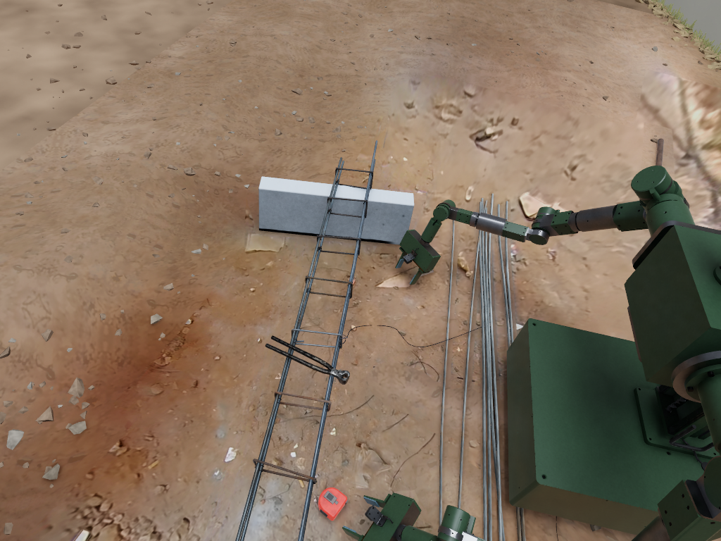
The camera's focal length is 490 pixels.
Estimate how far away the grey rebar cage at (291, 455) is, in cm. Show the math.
Physical size ~ 13.7 cm
Edge pixels: (261, 448), (317, 461)
Size in the image = sqrt((317 - 261)**2 + (461 - 448)**2) = 57 px
Distance = focal length * physical size / size in the image = 490 * 13.7 / 57 = 117.8 cm
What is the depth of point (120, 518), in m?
1.252
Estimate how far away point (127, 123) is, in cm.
231.2
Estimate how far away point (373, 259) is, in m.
1.955
